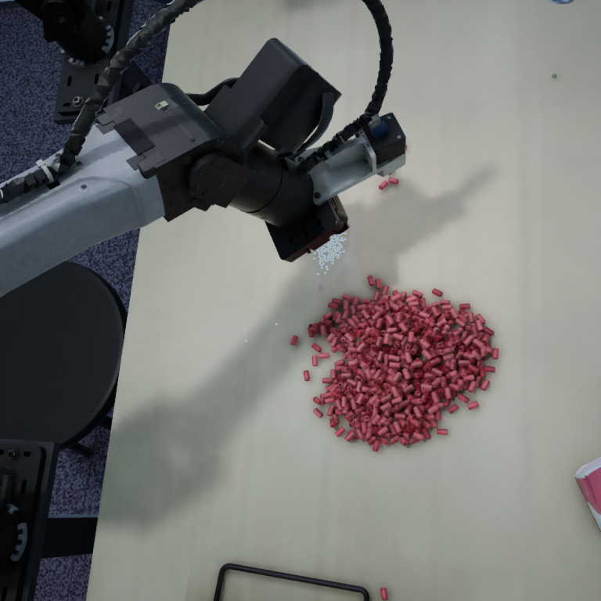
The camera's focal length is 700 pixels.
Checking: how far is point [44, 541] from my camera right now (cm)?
79.8
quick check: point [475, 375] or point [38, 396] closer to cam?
point [475, 375]
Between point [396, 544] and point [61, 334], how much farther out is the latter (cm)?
50.6
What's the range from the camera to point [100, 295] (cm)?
117.0
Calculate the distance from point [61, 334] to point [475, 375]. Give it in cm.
74.9
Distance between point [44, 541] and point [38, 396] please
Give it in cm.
39.2
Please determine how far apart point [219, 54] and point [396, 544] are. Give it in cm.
61.3
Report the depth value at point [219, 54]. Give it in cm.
87.9
